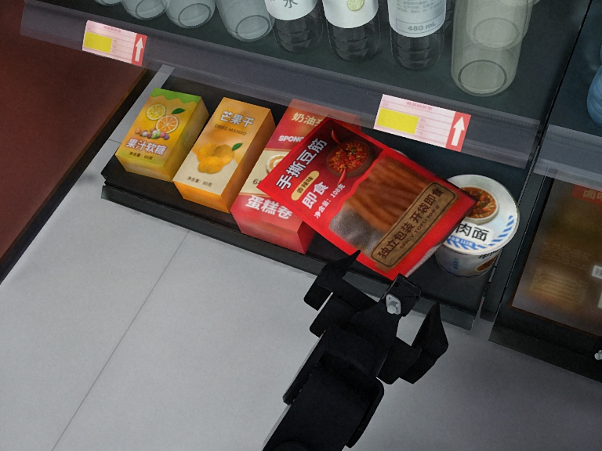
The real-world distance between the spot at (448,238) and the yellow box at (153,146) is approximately 53.2 cm.
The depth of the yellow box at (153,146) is 105.0 cm.
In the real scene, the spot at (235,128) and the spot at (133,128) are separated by 18.9 cm, point to point.
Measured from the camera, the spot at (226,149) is 101.2 cm away.
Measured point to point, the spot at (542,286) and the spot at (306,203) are 34.3 cm apart.
